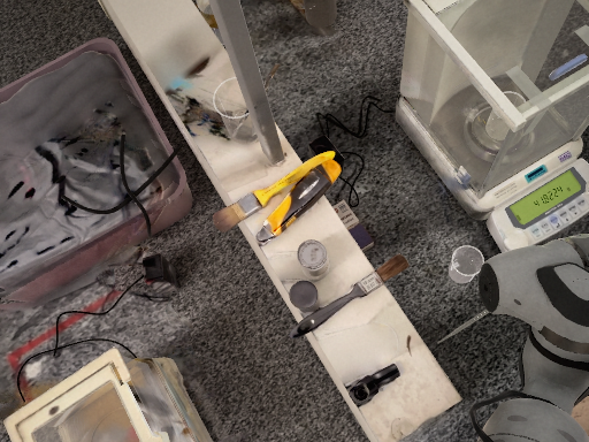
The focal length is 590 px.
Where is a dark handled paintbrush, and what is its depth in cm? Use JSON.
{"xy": [369, 287], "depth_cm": 79.4}
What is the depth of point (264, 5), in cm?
127.1
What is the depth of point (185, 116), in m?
0.922
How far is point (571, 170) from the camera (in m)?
1.003
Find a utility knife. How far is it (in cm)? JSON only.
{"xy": [292, 208], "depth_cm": 82.9}
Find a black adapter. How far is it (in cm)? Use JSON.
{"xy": [157, 279], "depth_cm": 99.9}
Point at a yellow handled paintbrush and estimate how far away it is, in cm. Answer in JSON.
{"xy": [228, 214], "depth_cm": 85.1}
